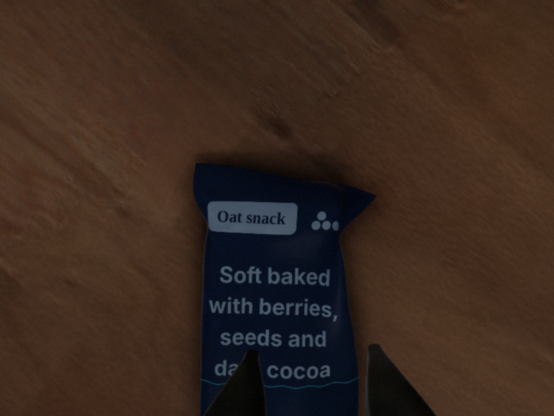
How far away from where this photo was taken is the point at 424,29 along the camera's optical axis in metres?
0.26

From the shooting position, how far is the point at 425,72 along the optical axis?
260 mm

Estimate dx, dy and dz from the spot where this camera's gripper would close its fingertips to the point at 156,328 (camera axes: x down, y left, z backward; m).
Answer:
(0.002, 0.052, -0.100)

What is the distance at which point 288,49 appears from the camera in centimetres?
26.0

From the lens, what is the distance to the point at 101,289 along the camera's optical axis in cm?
26.1

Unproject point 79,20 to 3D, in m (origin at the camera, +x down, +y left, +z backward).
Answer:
(-0.069, 0.072, -0.261)

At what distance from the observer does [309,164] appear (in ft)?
0.85

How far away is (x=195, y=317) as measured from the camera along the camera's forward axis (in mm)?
261

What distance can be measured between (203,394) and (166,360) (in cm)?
2.4

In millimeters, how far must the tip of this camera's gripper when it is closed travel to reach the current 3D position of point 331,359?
86

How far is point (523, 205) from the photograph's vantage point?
260mm

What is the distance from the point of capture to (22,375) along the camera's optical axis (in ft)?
0.86

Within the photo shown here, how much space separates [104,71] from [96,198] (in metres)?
0.05

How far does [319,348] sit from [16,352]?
112mm

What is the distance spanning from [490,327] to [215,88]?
0.13 meters

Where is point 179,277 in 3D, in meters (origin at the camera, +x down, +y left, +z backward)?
(0.026, 0.036, -0.261)

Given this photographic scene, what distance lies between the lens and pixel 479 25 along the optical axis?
25.9cm

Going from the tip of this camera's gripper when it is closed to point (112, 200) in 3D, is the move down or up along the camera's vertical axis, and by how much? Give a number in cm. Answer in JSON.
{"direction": "up", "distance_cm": 4.5}

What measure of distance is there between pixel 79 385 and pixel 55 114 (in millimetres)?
100

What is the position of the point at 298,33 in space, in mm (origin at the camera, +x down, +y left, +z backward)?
(-64, -8, -260)

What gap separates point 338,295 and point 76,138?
0.366 ft

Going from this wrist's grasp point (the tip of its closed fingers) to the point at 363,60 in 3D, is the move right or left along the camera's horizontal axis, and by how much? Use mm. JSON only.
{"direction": "right", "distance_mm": 24}
